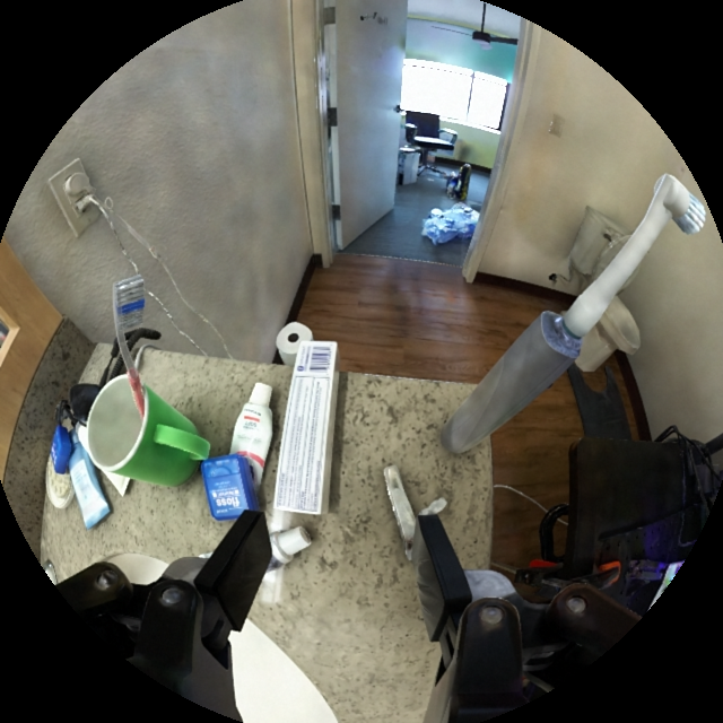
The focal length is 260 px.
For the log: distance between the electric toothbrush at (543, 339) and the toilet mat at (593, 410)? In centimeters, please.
Roughly 165.4 centimeters in a straight line.
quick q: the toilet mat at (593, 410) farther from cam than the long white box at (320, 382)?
yes
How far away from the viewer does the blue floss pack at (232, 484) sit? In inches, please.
Roughly 6.7 inches.
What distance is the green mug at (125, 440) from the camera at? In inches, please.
It's roughly 6.3 inches from the lens.
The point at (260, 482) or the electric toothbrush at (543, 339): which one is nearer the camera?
It looks like the electric toothbrush at (543, 339) is nearer.
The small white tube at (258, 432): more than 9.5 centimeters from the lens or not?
yes
